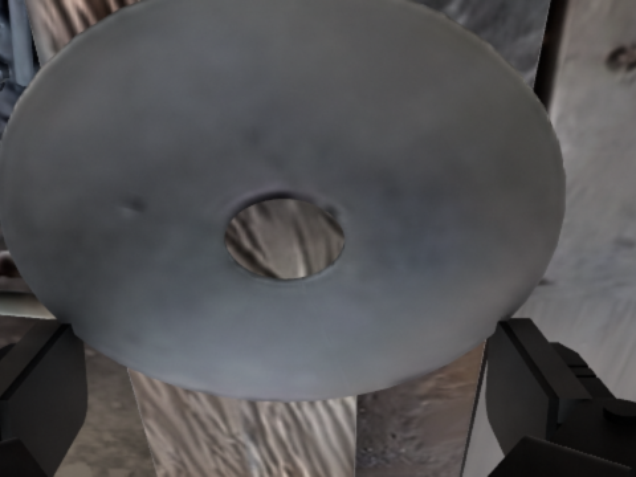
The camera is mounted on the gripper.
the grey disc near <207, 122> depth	10.9 centimeters
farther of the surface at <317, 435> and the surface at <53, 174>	the surface at <317, 435>
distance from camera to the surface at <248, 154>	11.3 centimeters
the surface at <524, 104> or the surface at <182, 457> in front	the surface at <524, 104>
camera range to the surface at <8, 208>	12.0 centimeters
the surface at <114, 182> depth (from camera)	11.6 centimeters
